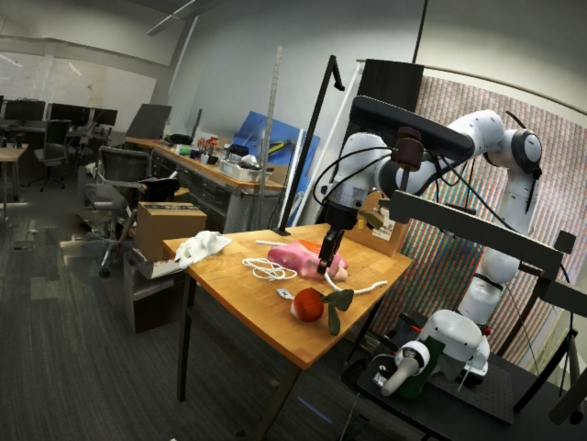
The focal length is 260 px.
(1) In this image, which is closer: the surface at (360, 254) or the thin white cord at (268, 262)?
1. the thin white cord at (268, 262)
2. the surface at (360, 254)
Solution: 1
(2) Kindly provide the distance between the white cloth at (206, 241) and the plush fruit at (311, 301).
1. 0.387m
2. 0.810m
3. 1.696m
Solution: 1
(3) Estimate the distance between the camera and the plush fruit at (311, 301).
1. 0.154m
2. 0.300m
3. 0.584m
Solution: 3
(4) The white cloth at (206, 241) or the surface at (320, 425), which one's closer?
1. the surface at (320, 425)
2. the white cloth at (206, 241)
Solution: 2
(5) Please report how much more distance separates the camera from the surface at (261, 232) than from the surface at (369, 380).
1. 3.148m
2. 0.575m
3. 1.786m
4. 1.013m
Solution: 2
